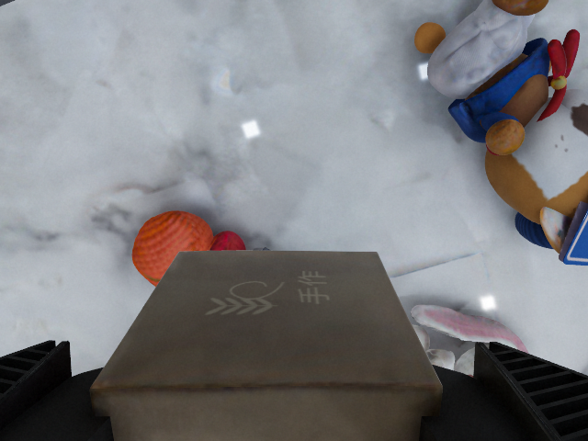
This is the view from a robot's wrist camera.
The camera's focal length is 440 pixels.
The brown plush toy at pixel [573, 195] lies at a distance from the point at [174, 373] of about 179 millimetres.
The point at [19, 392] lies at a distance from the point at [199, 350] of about 29 millimetres.
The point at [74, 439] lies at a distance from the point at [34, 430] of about 8 millimetres.
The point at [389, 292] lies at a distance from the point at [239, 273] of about 37 millimetres.
